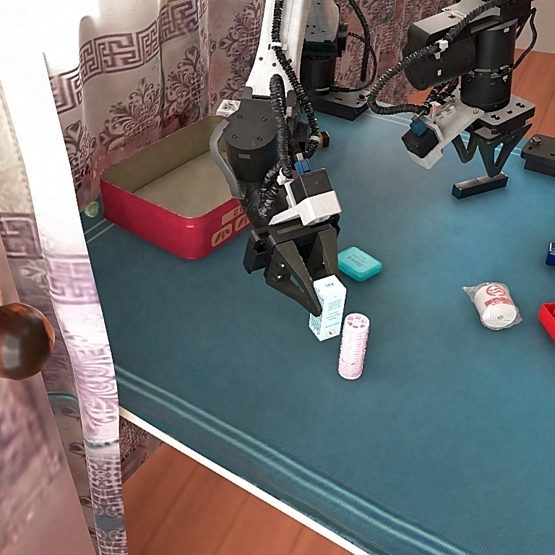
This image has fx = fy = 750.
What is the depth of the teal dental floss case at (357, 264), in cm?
95.1
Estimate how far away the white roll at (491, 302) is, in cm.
82.5
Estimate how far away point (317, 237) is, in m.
0.787
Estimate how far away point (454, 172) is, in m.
1.111
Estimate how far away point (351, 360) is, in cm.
76.7
